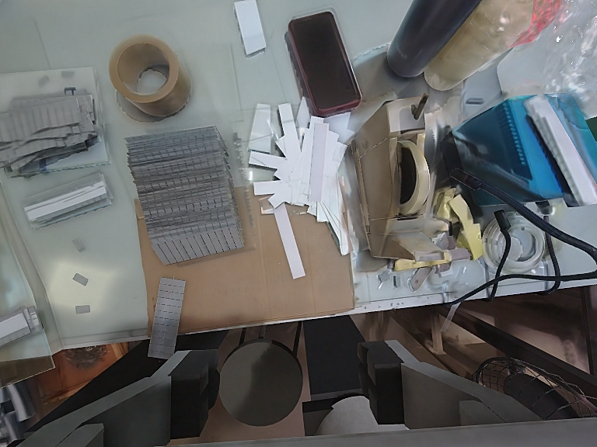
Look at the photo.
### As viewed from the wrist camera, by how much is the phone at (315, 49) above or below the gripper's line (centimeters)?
Up by 35.2 cm

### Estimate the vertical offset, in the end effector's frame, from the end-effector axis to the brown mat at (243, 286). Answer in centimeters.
Down by 2.9 cm

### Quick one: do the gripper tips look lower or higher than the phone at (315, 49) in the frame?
Lower

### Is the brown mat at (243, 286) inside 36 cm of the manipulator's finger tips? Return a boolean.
True

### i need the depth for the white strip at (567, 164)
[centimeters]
25.6 cm

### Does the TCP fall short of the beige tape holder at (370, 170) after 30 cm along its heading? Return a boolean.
False

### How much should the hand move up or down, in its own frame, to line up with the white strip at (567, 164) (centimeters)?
Up by 14.1 cm

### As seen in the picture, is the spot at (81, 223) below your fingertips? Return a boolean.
False

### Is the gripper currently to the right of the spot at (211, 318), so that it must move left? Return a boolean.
True

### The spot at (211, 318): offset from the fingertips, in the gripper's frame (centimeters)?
Left by 12.8 cm, down by 8.0 cm, forward by 26.2 cm

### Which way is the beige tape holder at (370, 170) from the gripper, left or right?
Right

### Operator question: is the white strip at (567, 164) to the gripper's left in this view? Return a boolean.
False

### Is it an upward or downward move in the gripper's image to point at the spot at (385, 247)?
Up

